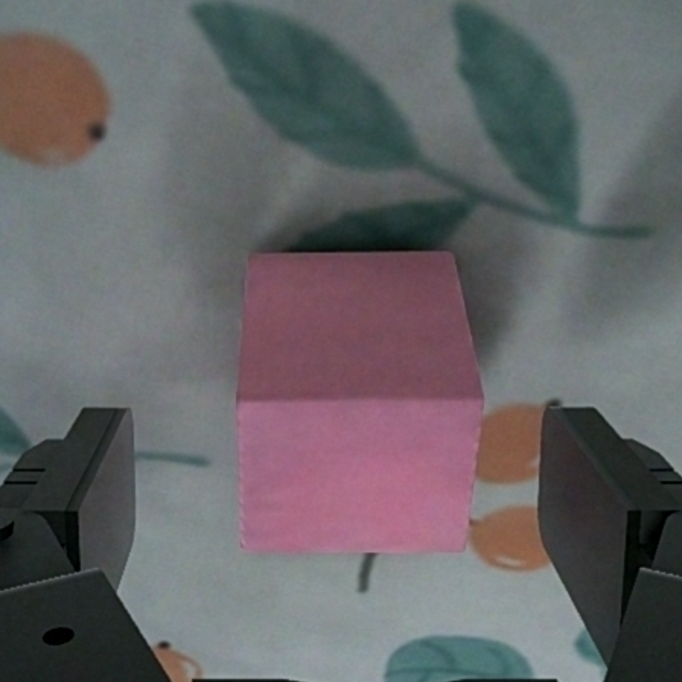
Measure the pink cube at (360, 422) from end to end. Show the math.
Actual size ~ 4.7 cm
Endpoints: (360, 253), (360, 552)
Apparent size = 552 - 253 = 299 px
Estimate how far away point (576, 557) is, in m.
0.134
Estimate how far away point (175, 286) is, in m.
0.173
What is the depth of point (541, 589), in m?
0.217
